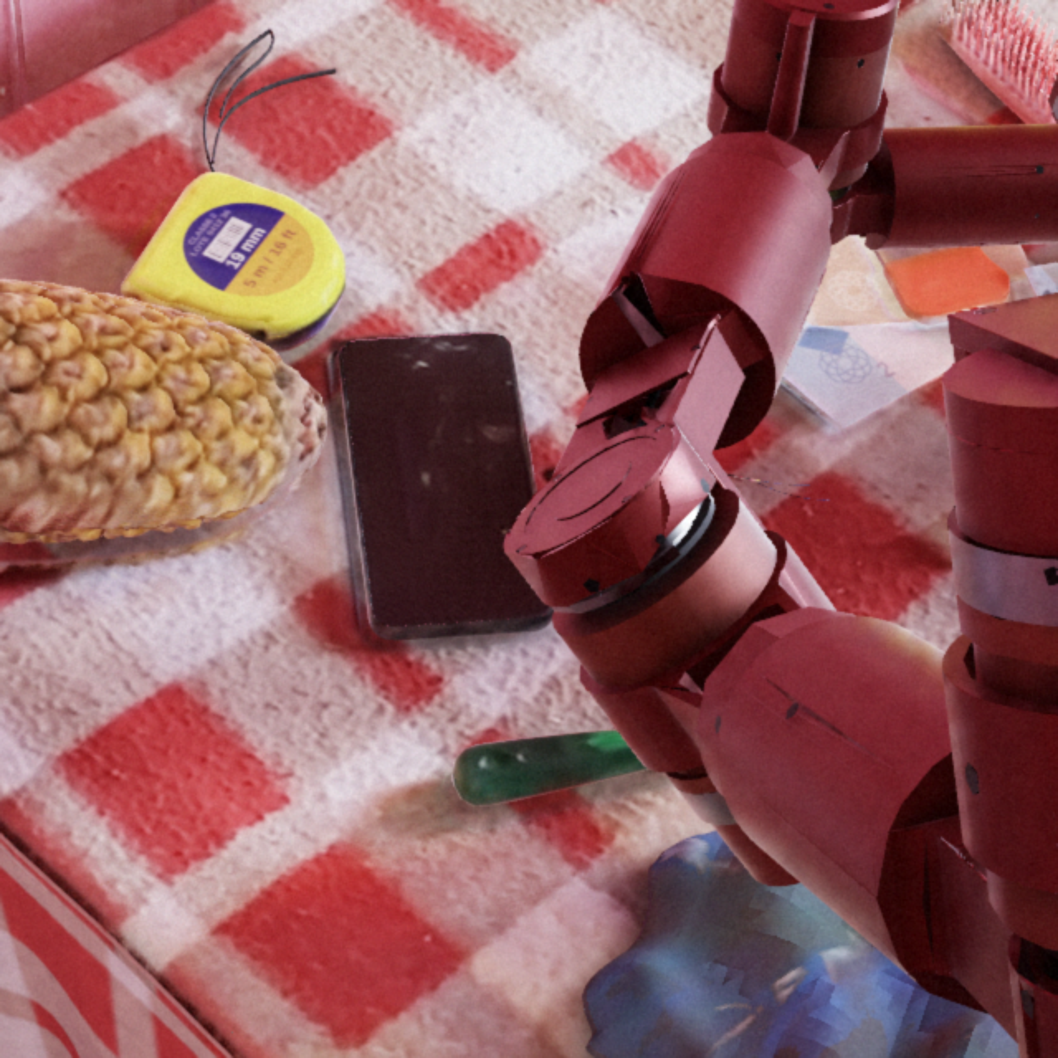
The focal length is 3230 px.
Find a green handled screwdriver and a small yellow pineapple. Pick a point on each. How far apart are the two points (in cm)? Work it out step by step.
Green handled screwdriver: pixel (503, 782), depth ≈ 122.3 cm
Small yellow pineapple: pixel (133, 425), depth ≈ 125.7 cm
Difference across the image ≈ 19.8 cm
Depth difference = 125.7 - 122.3 = 3.4 cm
Distance = √(difference across the image² + depth difference²) = √(19.8² + 3.4²) = 20.1 cm
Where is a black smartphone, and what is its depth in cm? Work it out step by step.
Position in the image: (443, 556)
Edges: (353, 496), (533, 475)
Span in pixels = √((533 - 353)² + (496 - 475)²) = 181 px
Actual span ≈ 7.5 cm
Distance = focal length × actual span / span in pixels = 3230 × 7.5 / 181 = 133.8 cm
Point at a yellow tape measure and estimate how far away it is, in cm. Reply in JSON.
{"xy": [247, 276], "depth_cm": 137.4}
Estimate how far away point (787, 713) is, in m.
0.851
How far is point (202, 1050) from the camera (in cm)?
118.6
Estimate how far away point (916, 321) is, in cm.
142.0
